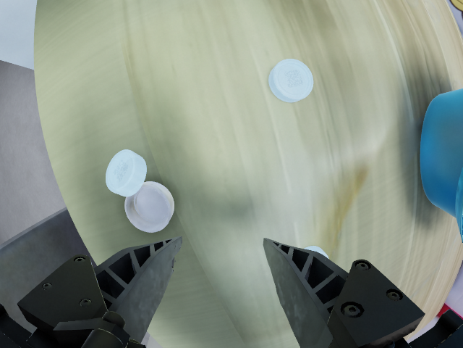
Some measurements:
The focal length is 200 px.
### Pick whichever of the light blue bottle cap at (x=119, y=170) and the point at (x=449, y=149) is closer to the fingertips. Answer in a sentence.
The light blue bottle cap at (x=119, y=170) is nearer.

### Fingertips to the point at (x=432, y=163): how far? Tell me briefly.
Something like 9.0 inches.

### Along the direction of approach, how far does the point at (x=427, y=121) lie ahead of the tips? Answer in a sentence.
It's 1.8 inches.

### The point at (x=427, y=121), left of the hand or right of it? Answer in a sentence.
I'd say right.

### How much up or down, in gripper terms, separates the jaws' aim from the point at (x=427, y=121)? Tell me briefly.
Roughly 3.6 inches up.

